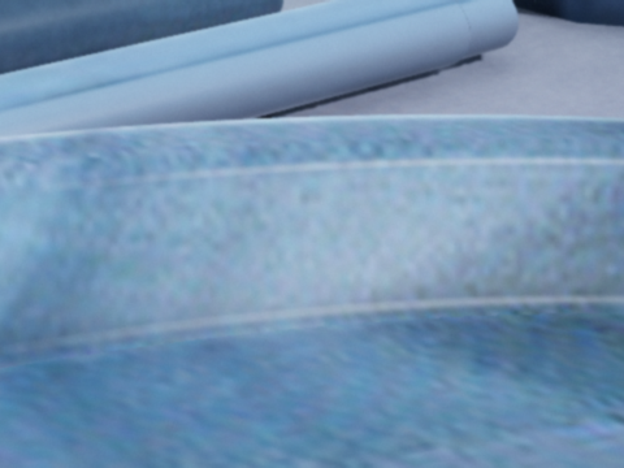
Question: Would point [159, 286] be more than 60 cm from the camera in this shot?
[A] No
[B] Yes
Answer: [A]

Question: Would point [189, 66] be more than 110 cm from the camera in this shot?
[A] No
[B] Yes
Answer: [A]

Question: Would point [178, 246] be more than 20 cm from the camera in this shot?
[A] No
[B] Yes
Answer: [B]

